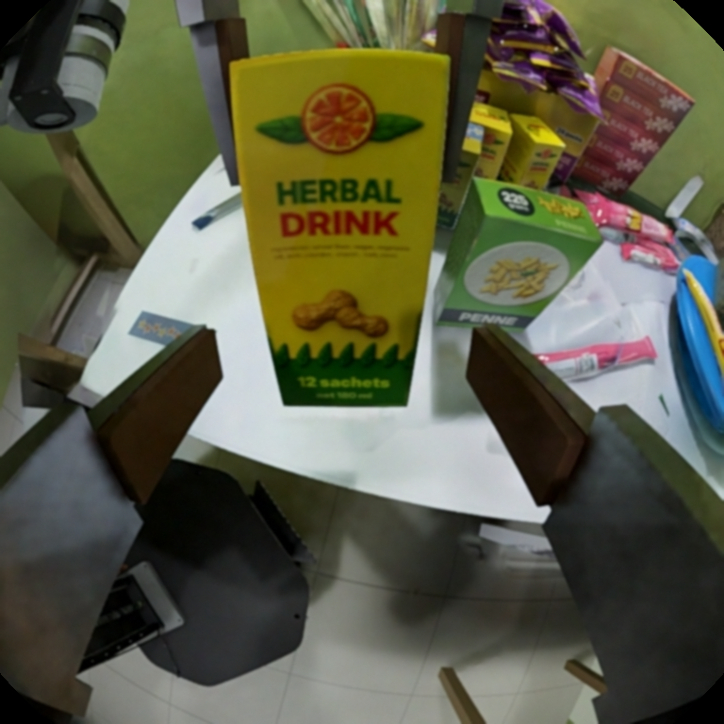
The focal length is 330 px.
pixel (197,264) horizontal side vs hand: left
L/R of pixel (517,242) w.r.t. gripper: right
forward TCP travel left to the yellow box seen at (339,343) (cm): 2.1
pixel (166,282) L/R of the fingertips: left
axial distance tip to pixel (197,264) (cm): 27.7
